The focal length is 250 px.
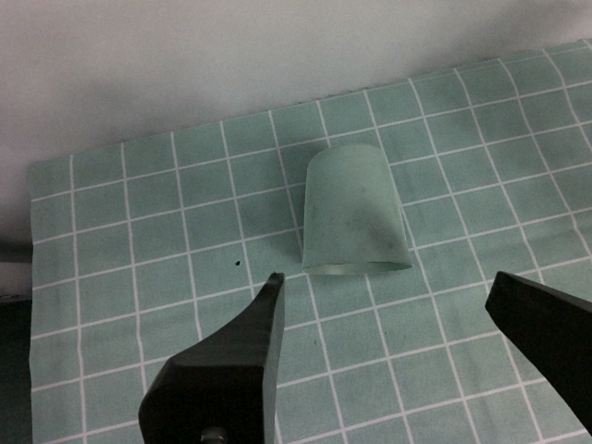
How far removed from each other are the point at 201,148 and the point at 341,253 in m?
0.170

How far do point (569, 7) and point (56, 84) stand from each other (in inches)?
16.13

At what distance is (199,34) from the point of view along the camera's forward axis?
0.524ft

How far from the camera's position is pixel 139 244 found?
21.5cm

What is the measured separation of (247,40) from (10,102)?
16.9 centimetres

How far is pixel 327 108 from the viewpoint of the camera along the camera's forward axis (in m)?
0.239

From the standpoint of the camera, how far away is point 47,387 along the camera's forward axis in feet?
0.634

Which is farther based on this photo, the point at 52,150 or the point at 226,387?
the point at 52,150

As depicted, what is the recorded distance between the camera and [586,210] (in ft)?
0.713

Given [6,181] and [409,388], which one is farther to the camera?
[6,181]

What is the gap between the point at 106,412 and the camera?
0.190 m

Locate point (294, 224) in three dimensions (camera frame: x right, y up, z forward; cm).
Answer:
(-0.1, -0.2, 21.8)

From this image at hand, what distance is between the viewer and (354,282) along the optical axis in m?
0.207

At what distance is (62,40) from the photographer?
144 mm

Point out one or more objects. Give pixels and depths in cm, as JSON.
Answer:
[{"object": "light green cup", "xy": [335, 191], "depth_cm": 15.7}]

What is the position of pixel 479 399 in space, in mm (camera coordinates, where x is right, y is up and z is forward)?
(140, -135, 190)

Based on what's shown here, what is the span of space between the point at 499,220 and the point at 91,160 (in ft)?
1.216
